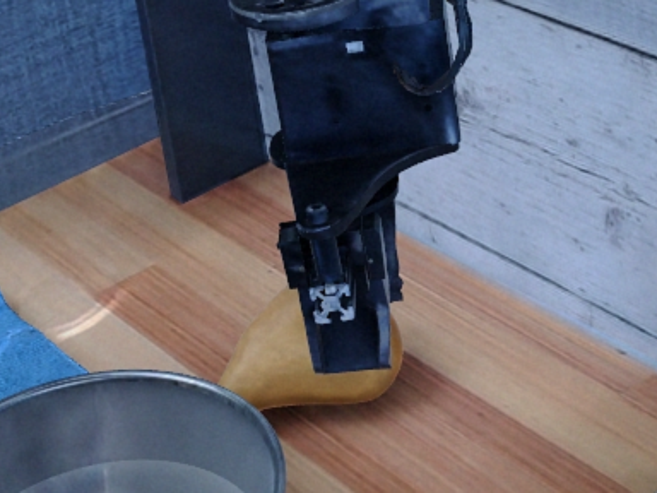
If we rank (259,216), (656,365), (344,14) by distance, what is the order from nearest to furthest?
1. (344,14)
2. (656,365)
3. (259,216)

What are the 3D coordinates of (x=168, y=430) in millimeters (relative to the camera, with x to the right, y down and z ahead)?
(-51, 59, 539)

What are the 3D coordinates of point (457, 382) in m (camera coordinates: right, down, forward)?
(0.045, 0.047, 0.586)

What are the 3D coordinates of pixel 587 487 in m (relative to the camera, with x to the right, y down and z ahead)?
(0.081, 0.075, 0.532)

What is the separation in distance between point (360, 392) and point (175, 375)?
7.0 centimetres

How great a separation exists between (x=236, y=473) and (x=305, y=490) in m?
0.03

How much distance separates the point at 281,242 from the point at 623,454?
0.532ft

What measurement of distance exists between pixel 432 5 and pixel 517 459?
0.18m

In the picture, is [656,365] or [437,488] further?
[656,365]

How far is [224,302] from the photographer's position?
2.124 feet

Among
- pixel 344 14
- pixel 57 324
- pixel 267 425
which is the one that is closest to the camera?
pixel 344 14

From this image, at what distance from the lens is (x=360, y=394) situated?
1.866ft

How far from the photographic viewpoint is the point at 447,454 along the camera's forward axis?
0.55 metres

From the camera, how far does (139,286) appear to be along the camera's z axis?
66.5cm

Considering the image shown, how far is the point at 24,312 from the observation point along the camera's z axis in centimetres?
66.0

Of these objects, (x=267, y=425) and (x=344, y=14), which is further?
(x=267, y=425)

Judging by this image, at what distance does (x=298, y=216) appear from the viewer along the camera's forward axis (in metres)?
0.42

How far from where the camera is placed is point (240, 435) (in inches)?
20.39

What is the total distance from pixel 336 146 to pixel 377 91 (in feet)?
0.06

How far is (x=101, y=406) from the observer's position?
0.54m

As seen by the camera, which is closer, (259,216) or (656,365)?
(656,365)

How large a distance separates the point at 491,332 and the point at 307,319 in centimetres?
17.1

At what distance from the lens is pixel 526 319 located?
24.11 inches
